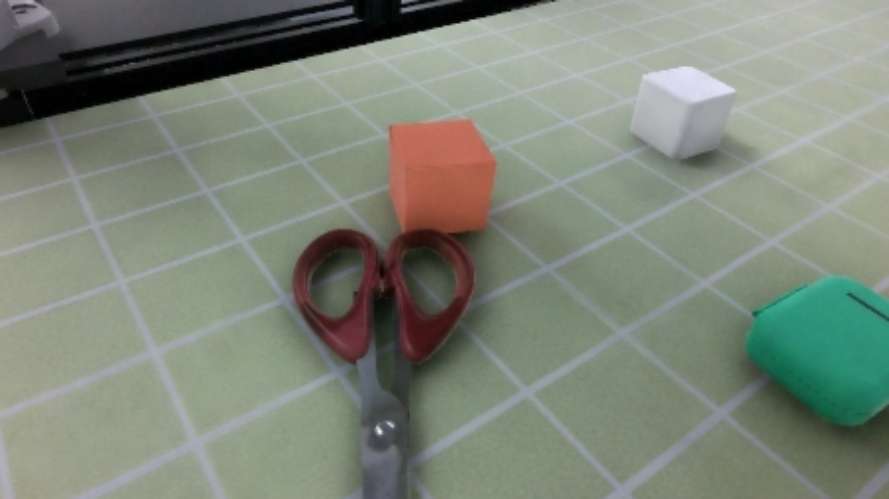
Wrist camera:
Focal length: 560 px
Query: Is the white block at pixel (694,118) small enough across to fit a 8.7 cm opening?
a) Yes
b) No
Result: a
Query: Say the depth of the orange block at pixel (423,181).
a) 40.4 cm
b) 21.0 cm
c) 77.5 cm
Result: b
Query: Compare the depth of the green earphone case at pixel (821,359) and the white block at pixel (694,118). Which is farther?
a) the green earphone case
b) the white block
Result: b
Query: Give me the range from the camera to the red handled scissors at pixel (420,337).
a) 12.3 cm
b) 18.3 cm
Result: b
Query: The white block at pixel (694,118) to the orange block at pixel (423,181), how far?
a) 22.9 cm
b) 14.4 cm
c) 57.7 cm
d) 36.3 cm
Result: b
